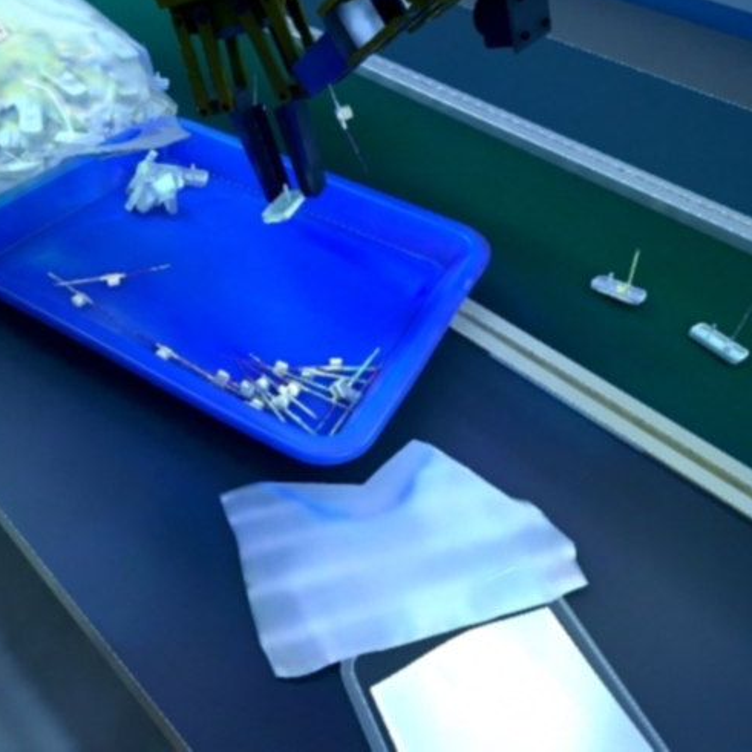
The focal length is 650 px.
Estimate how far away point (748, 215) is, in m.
0.661
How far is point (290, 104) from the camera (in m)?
0.430
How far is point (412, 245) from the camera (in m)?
0.539
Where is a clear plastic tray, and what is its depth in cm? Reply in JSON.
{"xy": [376, 728], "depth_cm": 27.9}
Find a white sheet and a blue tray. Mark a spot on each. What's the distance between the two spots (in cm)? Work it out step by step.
White sheet: pixel (434, 538), depth ≈ 35.2 cm
Blue tray: pixel (281, 285), depth ≈ 49.2 cm
Offset in the image plane ≈ 17.2 cm
Depth offset = 49.2 - 35.2 = 14.0 cm
Straight-line distance = √(offset in the image plane² + depth offset²) = √(17.2² + 14.0²) = 22.2 cm
